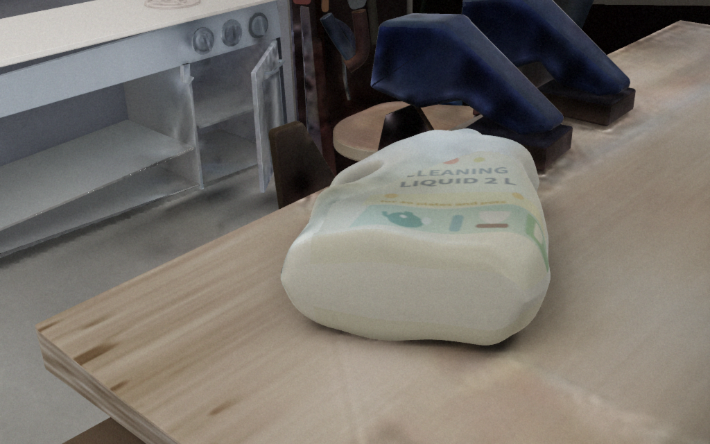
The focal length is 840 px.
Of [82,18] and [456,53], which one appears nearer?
[456,53]

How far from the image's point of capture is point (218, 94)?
2.053 m

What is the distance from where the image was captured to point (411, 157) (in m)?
0.235

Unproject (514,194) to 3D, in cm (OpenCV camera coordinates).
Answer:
(3.9, -0.7, 20.7)

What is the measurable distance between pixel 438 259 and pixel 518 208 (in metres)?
0.027

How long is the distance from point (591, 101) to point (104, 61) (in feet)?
4.776

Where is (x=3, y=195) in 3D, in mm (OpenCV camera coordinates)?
(-712, -53, 1695)

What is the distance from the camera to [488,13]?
0.335 meters

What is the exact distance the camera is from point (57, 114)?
1883 mm

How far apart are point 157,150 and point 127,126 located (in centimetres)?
17.6

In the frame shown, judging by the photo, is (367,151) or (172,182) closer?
(367,151)

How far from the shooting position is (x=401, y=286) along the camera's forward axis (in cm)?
19.3

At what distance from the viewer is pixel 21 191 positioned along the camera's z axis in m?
1.707

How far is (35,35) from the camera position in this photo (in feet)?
5.305

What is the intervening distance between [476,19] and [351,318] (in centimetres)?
18.0

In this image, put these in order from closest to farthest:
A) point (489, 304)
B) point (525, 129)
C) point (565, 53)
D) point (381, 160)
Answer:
point (489, 304), point (381, 160), point (525, 129), point (565, 53)

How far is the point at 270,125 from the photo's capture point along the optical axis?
1.873 meters
